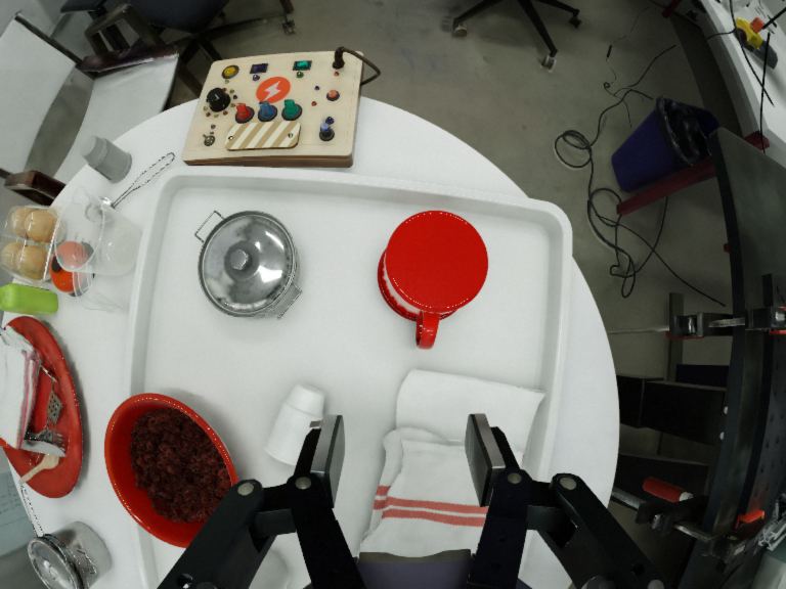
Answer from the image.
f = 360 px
Nearer to the end effector: the red mug at [433, 274] or the grey container?
a. the grey container
b. the red mug
=> b
I need the distance between the fingertips and the clear measuring cup.
a. 58.9 centimeters
b. 32.2 centimeters
c. 197.3 centimeters
d. 107.8 centimeters
=> b
find the forward offset of pixel [349, 246] from the fingertips along the approach axis
a. 21.6 centimeters
b. 42.6 centimeters
=> a
hand lined up w/ pixel [349, 246] to within 4.6 centimeters?
a. No
b. Yes
=> a
Is pixel [600, 323] on the gripper's right or left side?
a. right
b. left
=> a
